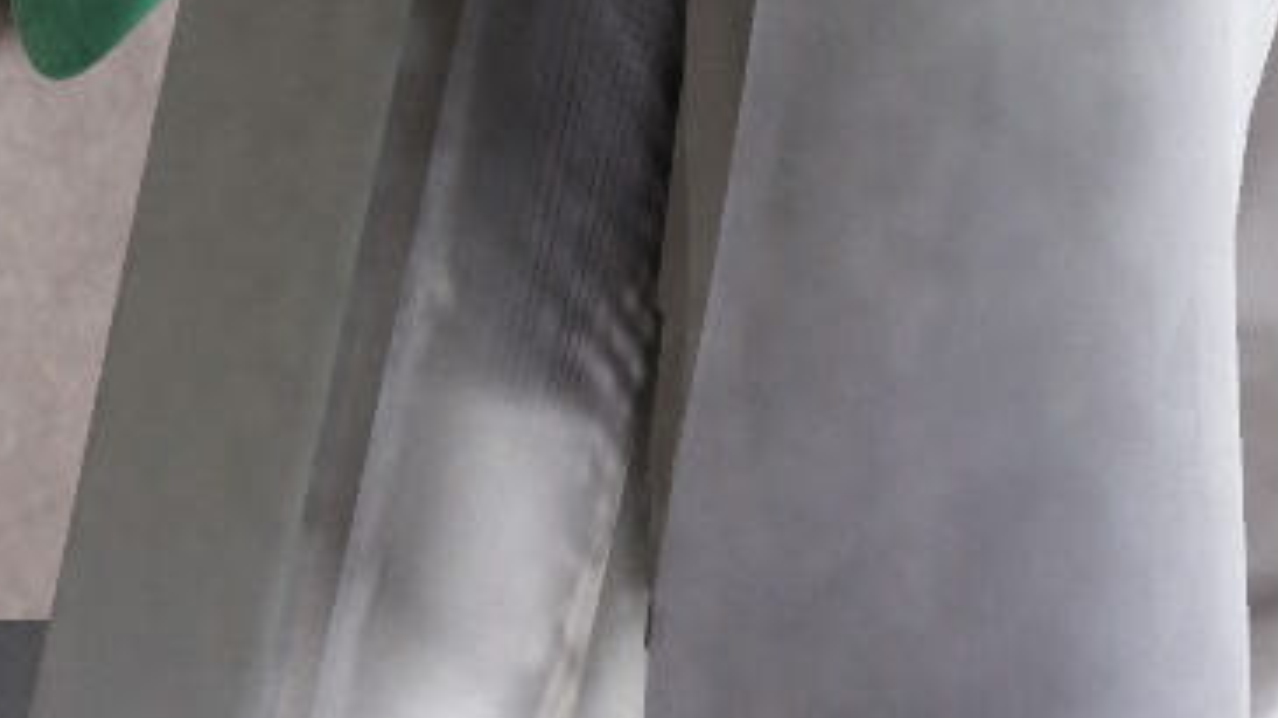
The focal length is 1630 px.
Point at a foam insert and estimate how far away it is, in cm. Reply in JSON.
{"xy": [866, 460], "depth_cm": 10.3}
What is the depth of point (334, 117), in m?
0.19
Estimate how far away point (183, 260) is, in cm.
19.7
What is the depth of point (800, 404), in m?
0.11
